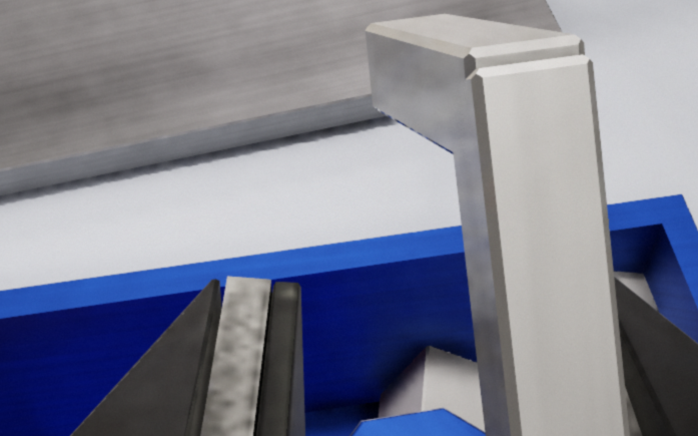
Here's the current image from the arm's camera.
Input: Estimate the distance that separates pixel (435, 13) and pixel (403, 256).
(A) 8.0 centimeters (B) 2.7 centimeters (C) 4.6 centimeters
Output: (A)
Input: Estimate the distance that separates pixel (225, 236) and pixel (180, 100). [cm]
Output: 2.4 centimeters
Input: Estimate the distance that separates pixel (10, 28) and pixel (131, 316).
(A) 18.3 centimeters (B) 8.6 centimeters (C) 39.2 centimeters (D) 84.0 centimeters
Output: (B)
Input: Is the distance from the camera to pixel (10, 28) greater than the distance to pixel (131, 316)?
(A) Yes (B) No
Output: (A)
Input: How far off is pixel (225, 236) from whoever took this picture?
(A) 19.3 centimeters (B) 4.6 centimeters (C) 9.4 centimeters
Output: (A)
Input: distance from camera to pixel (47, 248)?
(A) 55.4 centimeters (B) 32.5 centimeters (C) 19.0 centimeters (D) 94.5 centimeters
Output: (C)
